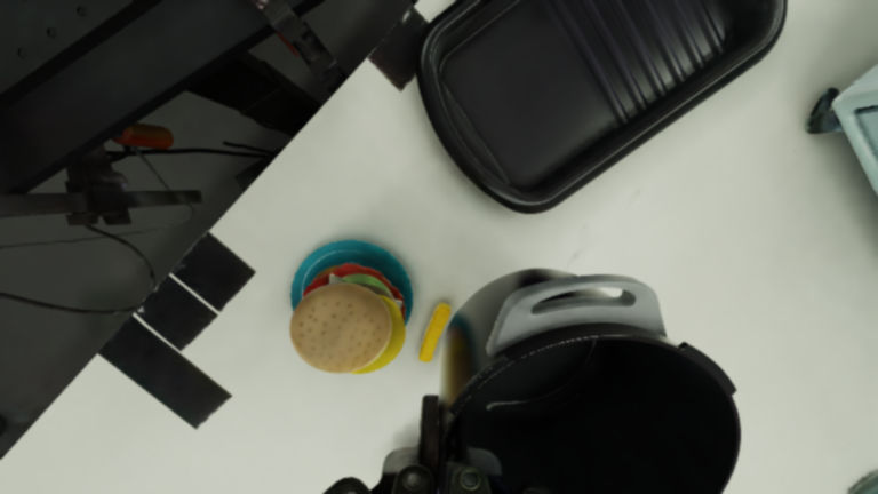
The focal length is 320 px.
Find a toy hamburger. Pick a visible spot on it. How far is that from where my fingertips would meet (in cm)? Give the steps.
Where the fingertips would meet: pixel (440, 414), depth ≈ 14.5 cm
Toy hamburger: pixel (350, 332), depth ≈ 20.8 cm
Forward = object depth - fingertip depth = 20.8 - 14.5 = 6.3 cm
Right of the fingertips ≈ -5.8 cm
Down from the fingertips ≈ -2.0 cm
Straight-line distance = √(forward² + right² + down²) = √(6.3² + (-5.8)² + (-2.0)²) = 8.8 cm
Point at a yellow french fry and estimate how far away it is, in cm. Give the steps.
Location: (426, 344)
Opposite edges: (422, 361), (445, 303)
Apparent size = √((445 - 422)² + (361 - 303)²) = 62 px
Real size ≈ 5.4 cm
Distance = focal length · real size / apparent size = 320 · 5.4 / 62 = 27.9 cm
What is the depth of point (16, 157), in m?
0.242
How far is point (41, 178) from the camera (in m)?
0.254
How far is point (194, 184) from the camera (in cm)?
100.2
